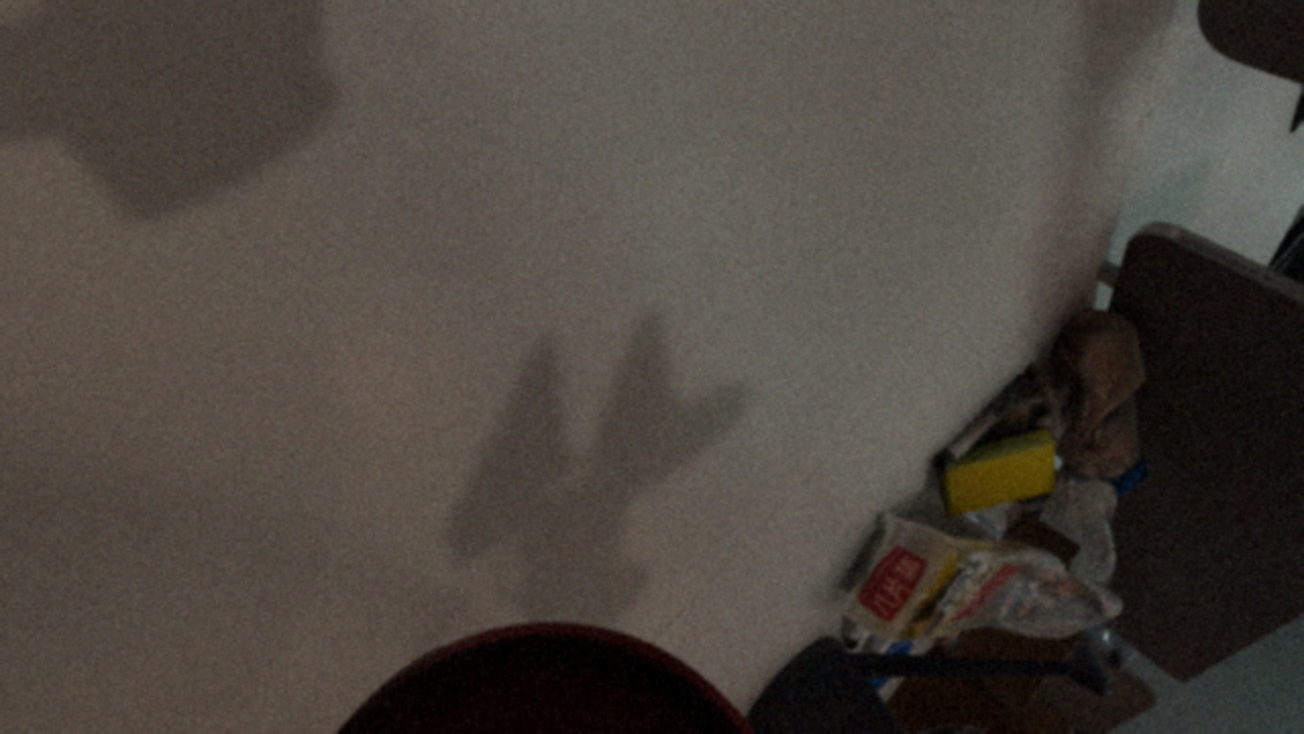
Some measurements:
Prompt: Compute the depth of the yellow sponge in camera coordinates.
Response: roughly 790 millimeters

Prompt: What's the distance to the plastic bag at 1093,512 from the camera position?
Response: roughly 821 millimeters

